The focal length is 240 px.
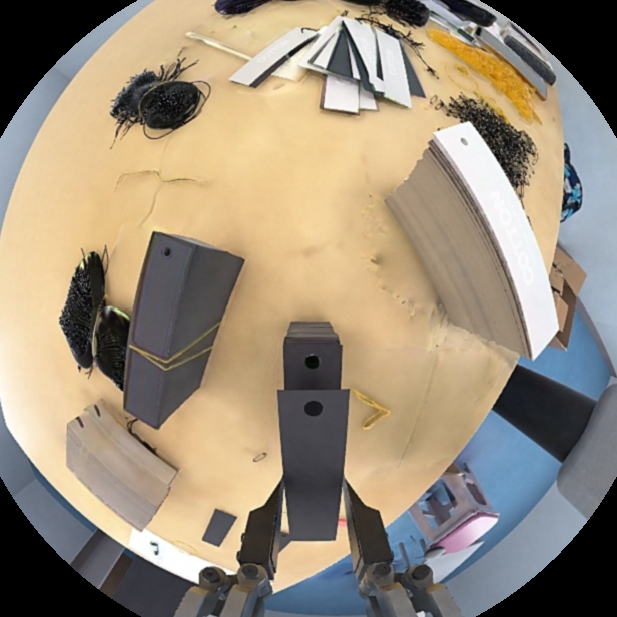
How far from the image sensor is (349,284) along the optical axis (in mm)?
195

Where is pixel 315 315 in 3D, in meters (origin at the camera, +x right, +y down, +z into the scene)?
(0.005, 0.005, 0.198)

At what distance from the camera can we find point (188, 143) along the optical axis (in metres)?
0.180

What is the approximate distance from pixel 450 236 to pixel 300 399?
0.400 ft

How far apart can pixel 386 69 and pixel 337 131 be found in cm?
10.7

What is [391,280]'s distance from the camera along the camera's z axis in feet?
0.637

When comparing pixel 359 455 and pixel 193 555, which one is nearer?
pixel 359 455

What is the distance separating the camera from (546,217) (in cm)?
18.3

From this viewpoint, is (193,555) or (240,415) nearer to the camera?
(240,415)

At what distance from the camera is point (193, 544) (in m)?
0.242

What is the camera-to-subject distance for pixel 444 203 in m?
0.107

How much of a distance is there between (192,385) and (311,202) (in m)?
0.184

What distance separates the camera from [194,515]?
9.04 inches

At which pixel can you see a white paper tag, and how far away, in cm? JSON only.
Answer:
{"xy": [534, 289], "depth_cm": 8.5}

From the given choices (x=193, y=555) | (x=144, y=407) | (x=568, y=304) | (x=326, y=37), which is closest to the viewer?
(x=144, y=407)

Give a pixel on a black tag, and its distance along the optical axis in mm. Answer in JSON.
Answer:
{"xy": [315, 485], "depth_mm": 106}

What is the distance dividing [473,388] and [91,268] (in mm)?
425

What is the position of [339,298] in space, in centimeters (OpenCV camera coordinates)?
(2.5, -0.8, 19.6)

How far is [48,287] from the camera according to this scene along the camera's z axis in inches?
7.72
